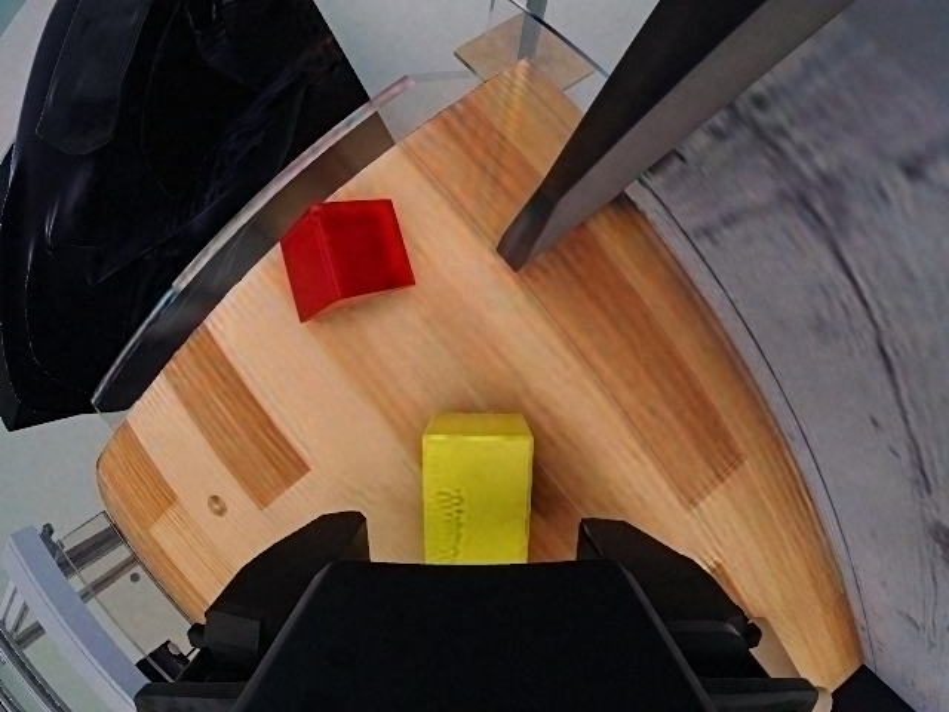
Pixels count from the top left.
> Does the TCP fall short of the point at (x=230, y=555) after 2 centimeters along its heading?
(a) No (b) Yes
(b)
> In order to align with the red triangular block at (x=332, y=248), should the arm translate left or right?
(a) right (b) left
(b)
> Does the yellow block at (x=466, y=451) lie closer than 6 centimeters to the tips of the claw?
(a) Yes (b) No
(a)
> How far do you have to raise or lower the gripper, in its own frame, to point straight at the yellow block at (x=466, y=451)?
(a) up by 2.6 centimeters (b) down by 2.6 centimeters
(a)
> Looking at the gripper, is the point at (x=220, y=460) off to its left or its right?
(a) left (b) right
(a)
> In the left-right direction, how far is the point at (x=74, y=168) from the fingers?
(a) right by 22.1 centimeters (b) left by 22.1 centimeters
(b)
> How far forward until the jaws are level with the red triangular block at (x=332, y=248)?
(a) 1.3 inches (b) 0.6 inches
(b)
